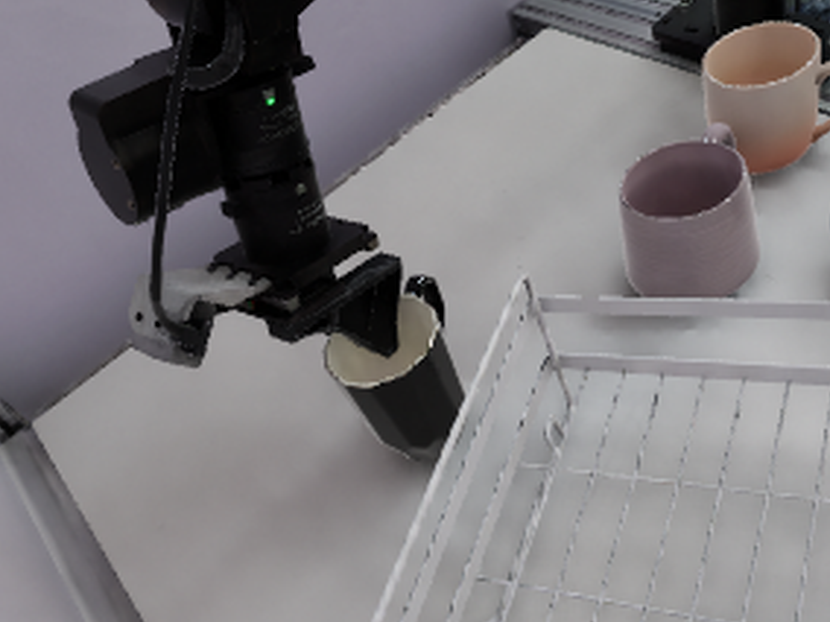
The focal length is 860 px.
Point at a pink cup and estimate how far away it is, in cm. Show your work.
Location: (737, 68)
Edges: (733, 32), (823, 136)
Span in the image = √((823 - 733)² + (136 - 32)²) = 138 px
Real span ≈ 11.4 cm
Depth = focal length × real span / span in the image = 860 × 11.4 / 138 = 71.0 cm
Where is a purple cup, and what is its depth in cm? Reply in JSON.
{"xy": [697, 182], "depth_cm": 68.7}
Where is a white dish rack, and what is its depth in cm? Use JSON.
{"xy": [822, 375], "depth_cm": 53.6}
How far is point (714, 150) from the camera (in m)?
0.65
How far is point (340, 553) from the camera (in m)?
0.64
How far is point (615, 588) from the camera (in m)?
0.56
